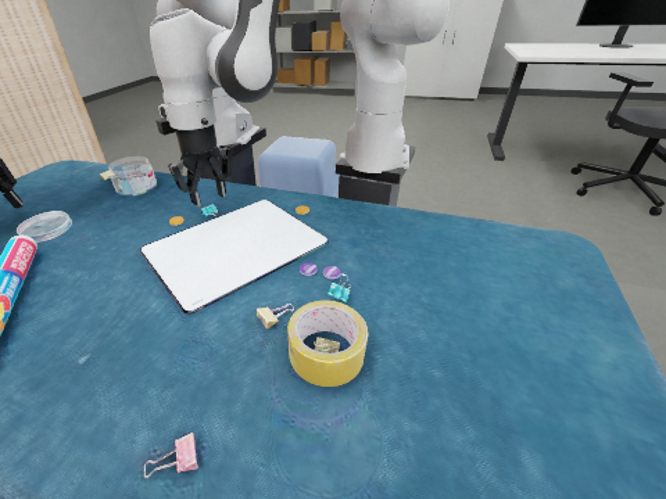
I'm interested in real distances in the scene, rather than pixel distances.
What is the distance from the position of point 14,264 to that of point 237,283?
0.387m

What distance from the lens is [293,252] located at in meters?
0.638

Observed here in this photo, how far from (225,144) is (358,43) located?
1.573ft

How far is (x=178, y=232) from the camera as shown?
67.9 centimetres

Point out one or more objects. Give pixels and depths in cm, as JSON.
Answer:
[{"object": "whiteboard", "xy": [186, 261], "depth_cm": 60.5}, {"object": "pink binder clip", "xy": [190, 463], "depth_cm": 33.5}, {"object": "yellow tape roll", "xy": [344, 368], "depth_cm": 41.3}]

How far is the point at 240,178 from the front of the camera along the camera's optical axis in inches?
43.86

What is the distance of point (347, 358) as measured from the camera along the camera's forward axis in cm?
40.5

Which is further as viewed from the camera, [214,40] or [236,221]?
[236,221]

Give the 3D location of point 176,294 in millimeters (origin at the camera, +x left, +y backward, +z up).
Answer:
(257, -536, -74)

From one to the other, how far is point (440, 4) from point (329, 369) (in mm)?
674

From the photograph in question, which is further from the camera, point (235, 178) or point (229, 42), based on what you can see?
point (235, 178)

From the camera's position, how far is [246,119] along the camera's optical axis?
1089 mm

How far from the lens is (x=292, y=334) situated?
0.427 metres

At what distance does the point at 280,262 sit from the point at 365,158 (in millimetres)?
407

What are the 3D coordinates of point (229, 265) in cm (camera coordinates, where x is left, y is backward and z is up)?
(18.9, -60.1, -2.8)

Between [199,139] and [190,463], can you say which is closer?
[190,463]

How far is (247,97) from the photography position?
55.7 centimetres

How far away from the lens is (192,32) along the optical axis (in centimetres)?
53.0
